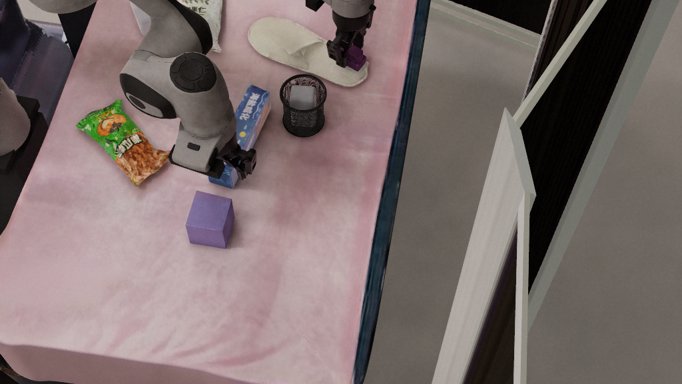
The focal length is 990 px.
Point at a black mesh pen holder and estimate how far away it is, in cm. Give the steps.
Pixel: (288, 118)
Edge pixels: (303, 74), (303, 137)
Size in the image = 137 - 74 = 63 px
Physical size ≈ 12.6 cm
Distance = focal length * physical size / size in the image = 990 * 12.6 / 63 = 198.0 cm
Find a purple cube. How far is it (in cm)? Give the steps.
Pixel: (211, 212)
Edge pixels: (204, 245), (216, 195)
Size in the image = sqrt((216 - 204)^2 + (245 - 195)^2) = 51 px
Physical size ≈ 9.9 cm
Distance = focal length * physical size / size in the image = 990 * 9.9 / 51 = 192.2 cm
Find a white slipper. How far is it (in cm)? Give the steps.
Pixel: (292, 47)
Edge pixels: (250, 27), (367, 74)
Size in the image = sqrt((367 - 250)^2 + (74 - 27)^2) = 126 px
Physical size ≈ 27.3 cm
Distance = focal length * physical size / size in the image = 990 * 27.3 / 126 = 214.5 cm
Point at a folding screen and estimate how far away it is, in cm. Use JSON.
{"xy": [534, 152], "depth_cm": 100.1}
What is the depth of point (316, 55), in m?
2.073
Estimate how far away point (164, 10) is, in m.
1.568
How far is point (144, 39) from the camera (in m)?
1.592
